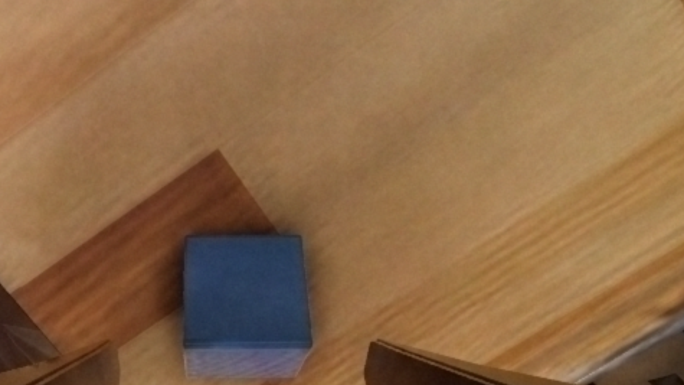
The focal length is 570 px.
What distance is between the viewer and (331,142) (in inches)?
5.61

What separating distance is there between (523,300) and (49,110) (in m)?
0.130

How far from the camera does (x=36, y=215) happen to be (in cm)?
12.9

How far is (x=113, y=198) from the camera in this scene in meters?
0.132

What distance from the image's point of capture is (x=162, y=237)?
0.138 meters

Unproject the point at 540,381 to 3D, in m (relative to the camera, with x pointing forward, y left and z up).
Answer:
(0.084, -0.025, -0.025)

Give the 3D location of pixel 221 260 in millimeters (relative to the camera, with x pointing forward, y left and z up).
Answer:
(137, 30, -16)

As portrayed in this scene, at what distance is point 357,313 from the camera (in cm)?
15.5

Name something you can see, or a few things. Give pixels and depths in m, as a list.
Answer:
- blue block (249,274): 0.137 m

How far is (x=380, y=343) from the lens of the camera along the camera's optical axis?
0.410 ft

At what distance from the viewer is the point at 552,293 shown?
0.545ft

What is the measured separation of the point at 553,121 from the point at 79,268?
12.3 cm

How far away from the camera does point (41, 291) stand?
13.3 cm

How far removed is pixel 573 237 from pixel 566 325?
0.024m

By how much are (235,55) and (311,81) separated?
19mm
